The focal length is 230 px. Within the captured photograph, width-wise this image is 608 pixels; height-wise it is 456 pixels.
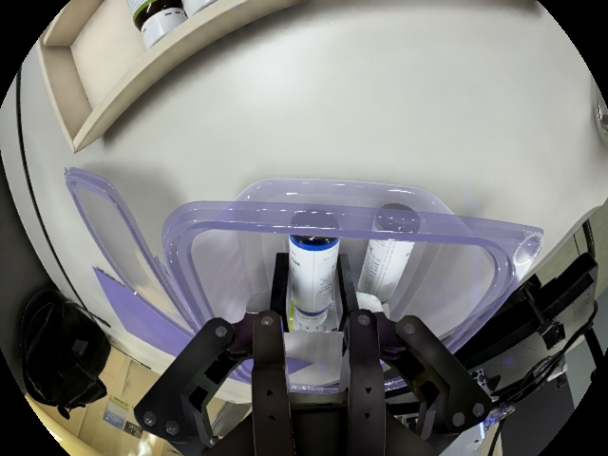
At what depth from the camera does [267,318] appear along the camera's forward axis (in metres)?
0.084

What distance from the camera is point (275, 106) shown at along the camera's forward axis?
9.2cm

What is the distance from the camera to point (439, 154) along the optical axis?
3.75 inches

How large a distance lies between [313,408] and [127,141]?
177 millimetres

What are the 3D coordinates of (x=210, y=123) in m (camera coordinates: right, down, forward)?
(-0.047, -0.053, 0.098)

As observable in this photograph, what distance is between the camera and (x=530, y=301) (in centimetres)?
16.2

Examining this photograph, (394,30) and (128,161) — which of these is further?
(128,161)

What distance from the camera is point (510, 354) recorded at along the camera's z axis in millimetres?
190

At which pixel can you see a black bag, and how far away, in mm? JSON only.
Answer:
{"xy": [91, 346], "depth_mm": 404}

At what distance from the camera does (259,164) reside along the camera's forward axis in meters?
0.111

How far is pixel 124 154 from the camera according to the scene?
0.110m

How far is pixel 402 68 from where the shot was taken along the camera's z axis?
7.4 centimetres

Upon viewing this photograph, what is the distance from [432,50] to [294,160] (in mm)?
87

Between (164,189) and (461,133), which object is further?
(164,189)

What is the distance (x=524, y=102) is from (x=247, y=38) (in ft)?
0.478

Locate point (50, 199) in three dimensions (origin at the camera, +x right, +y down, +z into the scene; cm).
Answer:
(-30.8, -3.4, 14.5)

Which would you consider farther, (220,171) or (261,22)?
(220,171)

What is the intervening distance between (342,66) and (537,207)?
0.536ft
